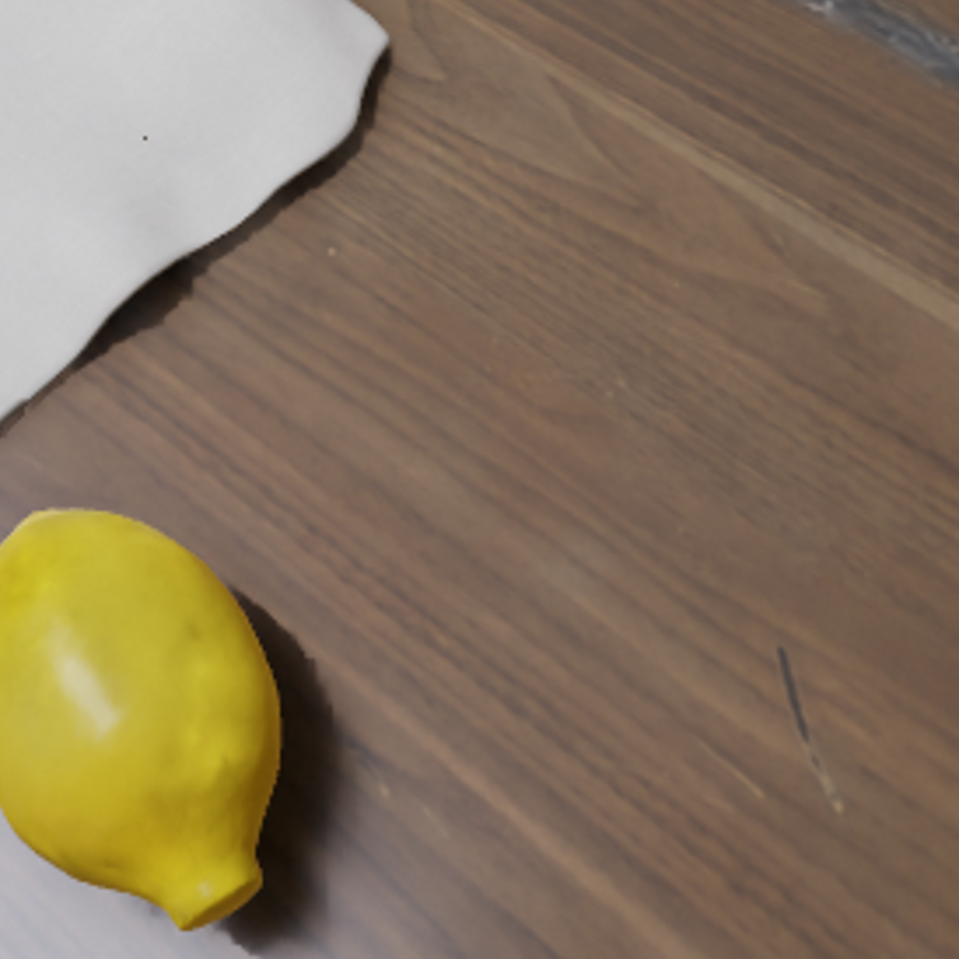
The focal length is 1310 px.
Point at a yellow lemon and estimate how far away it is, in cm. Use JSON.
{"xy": [92, 670], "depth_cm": 24.5}
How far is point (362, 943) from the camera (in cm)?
27.6
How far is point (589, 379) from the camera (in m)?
0.343
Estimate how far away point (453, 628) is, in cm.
31.0
